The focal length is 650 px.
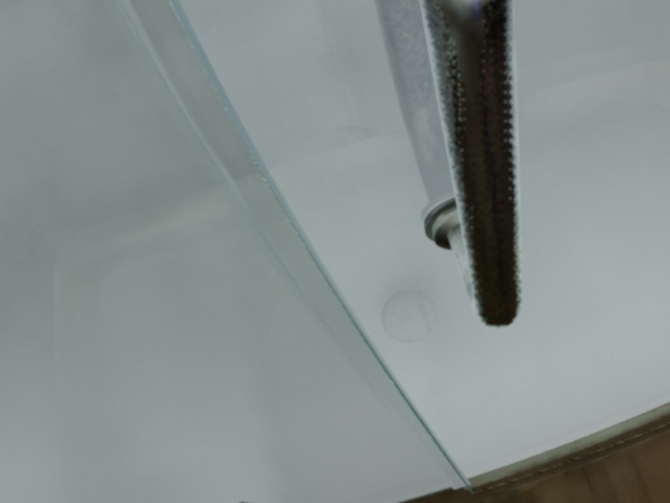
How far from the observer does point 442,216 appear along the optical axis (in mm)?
280

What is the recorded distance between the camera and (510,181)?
15.7cm

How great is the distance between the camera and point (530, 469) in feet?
3.556

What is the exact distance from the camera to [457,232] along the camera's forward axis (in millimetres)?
279

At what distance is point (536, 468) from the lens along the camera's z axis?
1.082 meters

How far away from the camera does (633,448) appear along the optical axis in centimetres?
106.4
